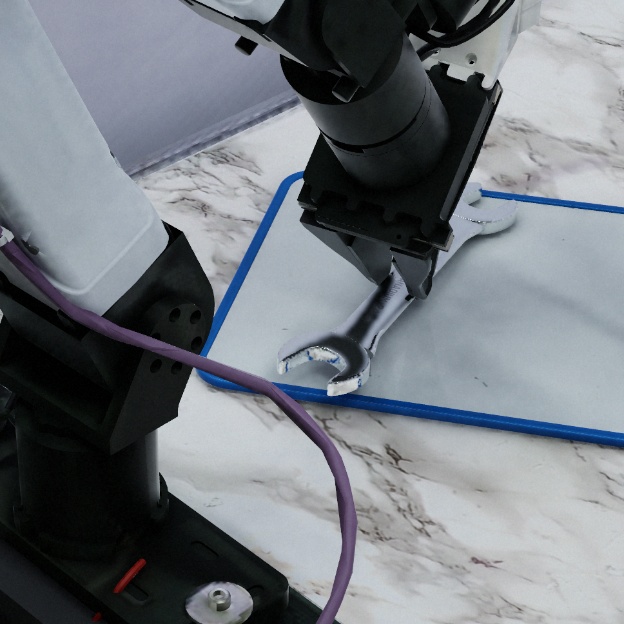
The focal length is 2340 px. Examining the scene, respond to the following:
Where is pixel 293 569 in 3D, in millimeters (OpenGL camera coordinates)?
(-8, -117, -1057)

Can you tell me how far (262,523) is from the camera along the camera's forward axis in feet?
3.56

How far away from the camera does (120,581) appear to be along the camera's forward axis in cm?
101.2

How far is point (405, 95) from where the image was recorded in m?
1.06

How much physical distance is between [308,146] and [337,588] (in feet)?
1.60

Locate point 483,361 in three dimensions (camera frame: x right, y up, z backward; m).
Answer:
(0.087, -0.025, -1.183)

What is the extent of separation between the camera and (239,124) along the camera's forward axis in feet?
4.65

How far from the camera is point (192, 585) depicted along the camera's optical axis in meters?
1.01

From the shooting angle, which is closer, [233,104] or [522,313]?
[522,313]

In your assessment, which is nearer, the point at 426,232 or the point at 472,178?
the point at 426,232

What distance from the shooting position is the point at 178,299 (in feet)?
3.23

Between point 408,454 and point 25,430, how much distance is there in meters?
0.21

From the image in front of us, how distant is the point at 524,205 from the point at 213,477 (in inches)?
11.42

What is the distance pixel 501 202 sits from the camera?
130.9 centimetres

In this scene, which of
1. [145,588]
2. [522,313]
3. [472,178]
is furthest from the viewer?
[472,178]

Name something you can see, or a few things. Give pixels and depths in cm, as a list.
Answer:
- silver wrench [347,351]: 115.3 cm

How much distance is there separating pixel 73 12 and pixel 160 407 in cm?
39.9

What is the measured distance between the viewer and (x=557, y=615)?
1.03m
